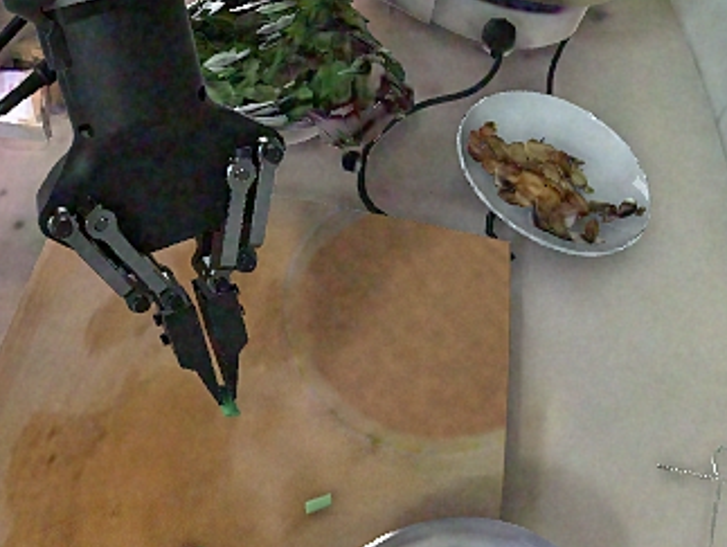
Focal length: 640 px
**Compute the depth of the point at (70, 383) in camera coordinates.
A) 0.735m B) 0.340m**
B

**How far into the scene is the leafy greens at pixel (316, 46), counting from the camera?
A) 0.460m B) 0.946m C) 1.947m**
A

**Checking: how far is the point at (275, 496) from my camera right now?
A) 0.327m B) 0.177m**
A

